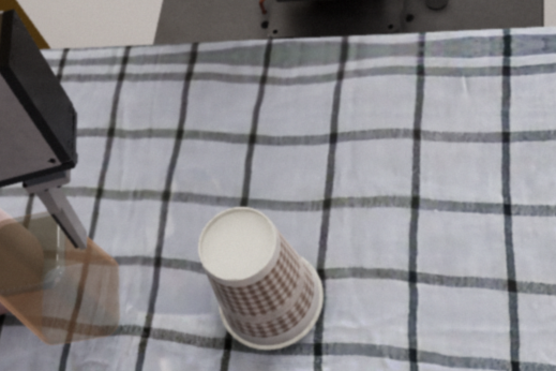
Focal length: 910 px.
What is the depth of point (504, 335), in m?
0.576
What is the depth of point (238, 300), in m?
0.564
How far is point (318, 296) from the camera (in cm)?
61.9
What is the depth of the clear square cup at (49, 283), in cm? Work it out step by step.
Real span: about 7.3 cm
Edges: (17, 318), (90, 239)
Span in pixels = sqrt((90 - 17)^2 + (318 - 239)^2) = 108 px
Distance from the camera = focal length * real span / span in pixels = 910 * 7.3 / 108 = 61.5 cm
